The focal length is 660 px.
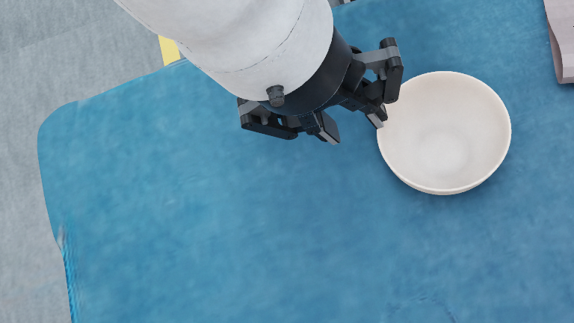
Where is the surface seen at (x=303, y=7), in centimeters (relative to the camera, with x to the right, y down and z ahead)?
(0.9, -8.7, 37.5)

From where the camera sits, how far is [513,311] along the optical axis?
580 mm

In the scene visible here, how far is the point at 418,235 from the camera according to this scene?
0.62 m

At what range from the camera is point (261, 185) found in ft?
2.19

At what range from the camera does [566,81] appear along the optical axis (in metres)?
0.63

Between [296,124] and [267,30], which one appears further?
[296,124]

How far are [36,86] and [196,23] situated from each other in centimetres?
143.4

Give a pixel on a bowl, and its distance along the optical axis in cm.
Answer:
[457,122], 64.4 cm

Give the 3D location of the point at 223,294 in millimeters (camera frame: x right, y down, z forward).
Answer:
(-60, 127, 635)

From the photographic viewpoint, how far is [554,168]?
24.34 inches

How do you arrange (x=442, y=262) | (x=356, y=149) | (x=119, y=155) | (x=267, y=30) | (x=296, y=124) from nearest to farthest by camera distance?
(x=267, y=30) → (x=296, y=124) → (x=442, y=262) → (x=356, y=149) → (x=119, y=155)

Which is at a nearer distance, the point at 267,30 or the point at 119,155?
the point at 267,30

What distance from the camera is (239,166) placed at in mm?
681

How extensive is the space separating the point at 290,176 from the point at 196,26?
34.7 centimetres

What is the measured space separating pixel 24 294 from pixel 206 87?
94.4 centimetres

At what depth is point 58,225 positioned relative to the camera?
69.6 centimetres

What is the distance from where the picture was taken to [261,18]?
0.35 metres

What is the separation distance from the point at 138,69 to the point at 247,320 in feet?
3.58
